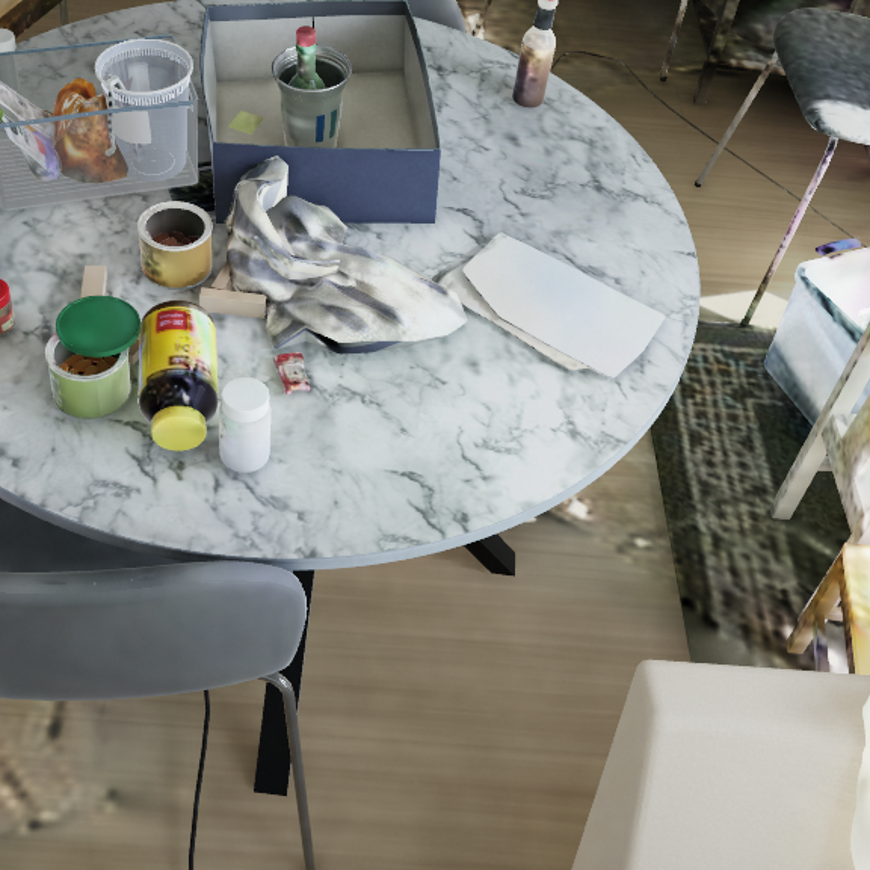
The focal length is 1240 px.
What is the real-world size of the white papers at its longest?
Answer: Roughly 0.26 m.
